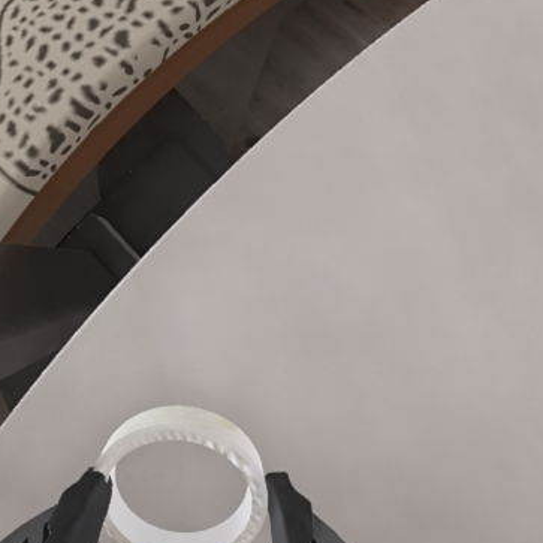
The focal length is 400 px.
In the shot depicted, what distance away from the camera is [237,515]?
0.094 metres

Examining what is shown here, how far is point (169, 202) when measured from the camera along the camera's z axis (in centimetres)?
78.4

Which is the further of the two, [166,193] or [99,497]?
[166,193]

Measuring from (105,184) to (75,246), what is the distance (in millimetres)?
159

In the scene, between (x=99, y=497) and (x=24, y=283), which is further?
(x=24, y=283)

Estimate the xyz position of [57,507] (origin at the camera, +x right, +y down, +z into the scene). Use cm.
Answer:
(-4.5, 4.9, 6.5)

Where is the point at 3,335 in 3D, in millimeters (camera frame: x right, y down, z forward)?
(-211, 45, 263)

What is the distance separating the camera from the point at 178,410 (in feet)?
0.296

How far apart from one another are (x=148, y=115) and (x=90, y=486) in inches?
32.73

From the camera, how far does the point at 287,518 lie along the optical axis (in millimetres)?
72

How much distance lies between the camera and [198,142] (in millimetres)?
793

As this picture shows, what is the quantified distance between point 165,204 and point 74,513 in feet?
2.500

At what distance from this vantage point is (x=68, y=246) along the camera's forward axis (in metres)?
0.684

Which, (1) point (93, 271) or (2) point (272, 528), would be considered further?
(1) point (93, 271)

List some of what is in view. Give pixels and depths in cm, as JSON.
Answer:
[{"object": "clear tape roll", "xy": [241, 455], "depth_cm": 8.4}]

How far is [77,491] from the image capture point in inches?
2.78

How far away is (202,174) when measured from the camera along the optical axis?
2.596ft

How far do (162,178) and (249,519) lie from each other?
771 mm
